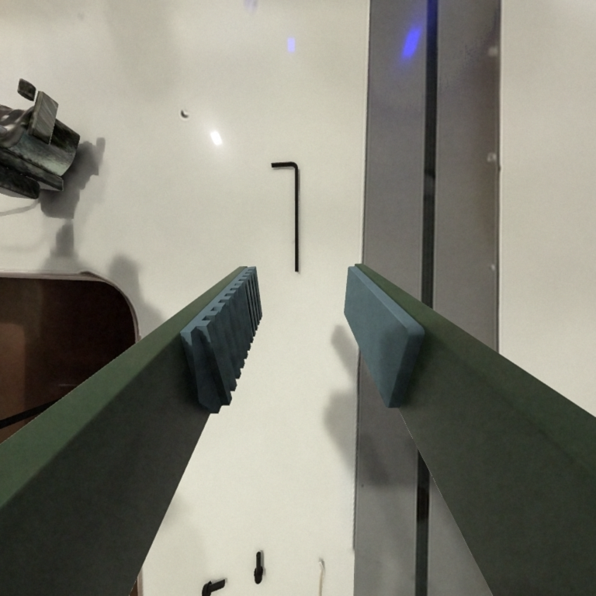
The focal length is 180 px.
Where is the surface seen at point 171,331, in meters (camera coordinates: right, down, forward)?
(-0.023, 0.006, 0.033)

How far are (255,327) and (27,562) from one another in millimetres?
60

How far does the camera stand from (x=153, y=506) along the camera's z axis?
0.086 feet

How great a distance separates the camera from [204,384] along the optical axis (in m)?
0.04

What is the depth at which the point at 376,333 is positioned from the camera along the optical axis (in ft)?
0.15

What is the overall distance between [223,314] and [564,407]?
0.05 m

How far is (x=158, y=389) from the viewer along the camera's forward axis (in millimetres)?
28

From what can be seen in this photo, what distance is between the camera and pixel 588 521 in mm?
14

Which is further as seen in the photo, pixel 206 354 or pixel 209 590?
pixel 209 590

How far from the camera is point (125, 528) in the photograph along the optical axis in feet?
0.07

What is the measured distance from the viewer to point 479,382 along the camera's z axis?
0.075 ft

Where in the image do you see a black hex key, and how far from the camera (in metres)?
(296, 250), 0.191 metres

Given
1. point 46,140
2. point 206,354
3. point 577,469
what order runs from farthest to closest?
point 46,140
point 206,354
point 577,469

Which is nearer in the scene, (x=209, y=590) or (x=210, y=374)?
(x=210, y=374)

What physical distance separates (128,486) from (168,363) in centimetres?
1.5

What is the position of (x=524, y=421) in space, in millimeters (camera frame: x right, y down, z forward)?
(23, 13, 18)

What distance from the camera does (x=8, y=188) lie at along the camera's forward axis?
0.591 feet

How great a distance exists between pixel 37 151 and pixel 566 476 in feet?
1.25
